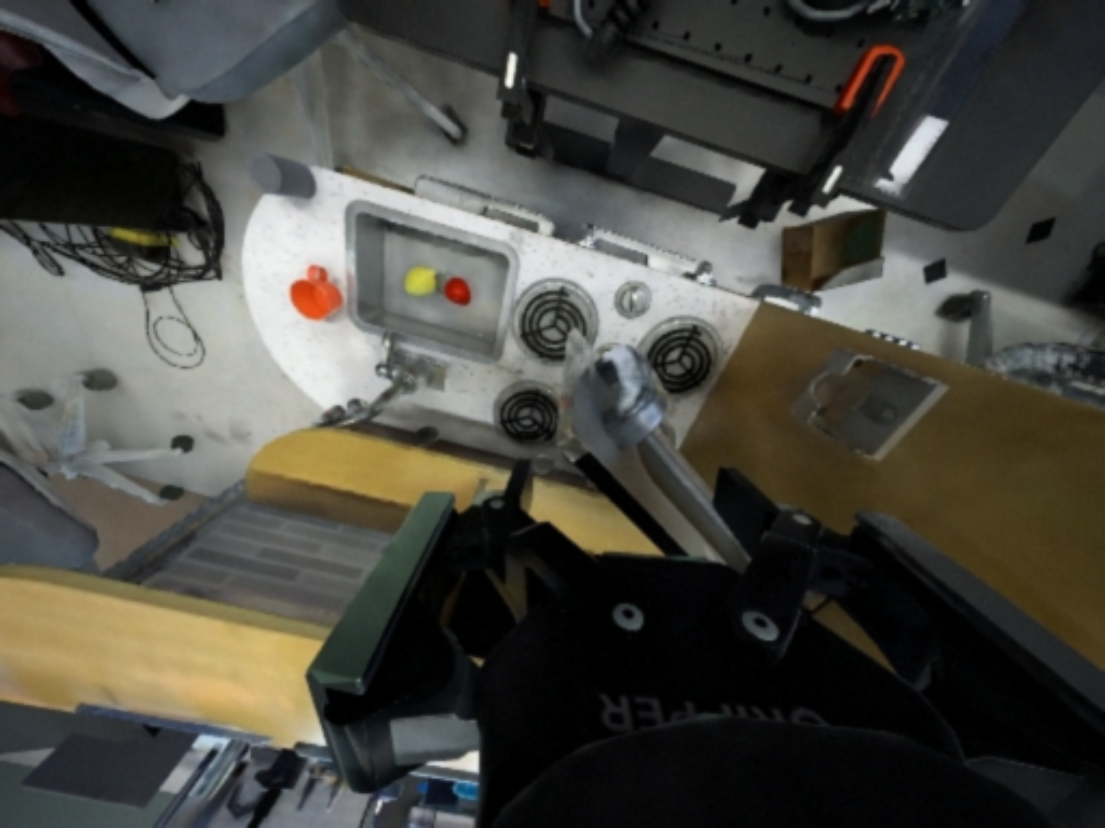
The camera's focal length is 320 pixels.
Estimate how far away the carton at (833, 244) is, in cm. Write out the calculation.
True size ≈ 17.1 cm
Edge pixels: (827, 218), (843, 286)
Size in pixels = sqrt((843 - 827)^2 + (286 - 218)^2) = 70 px
Depth = focal length * true size / size in pixels = 320 * 17.1 / 70 = 78.2 cm
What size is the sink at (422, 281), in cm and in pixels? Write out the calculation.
True size ≈ 25.5 cm
Edge pixels: (345, 260), (511, 306)
Size in pixels = sqrt((511 - 345)^2 + (306 - 260)^2) = 172 px
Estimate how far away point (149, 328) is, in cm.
116.7
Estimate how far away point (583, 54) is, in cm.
26.4
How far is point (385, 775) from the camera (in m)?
0.06
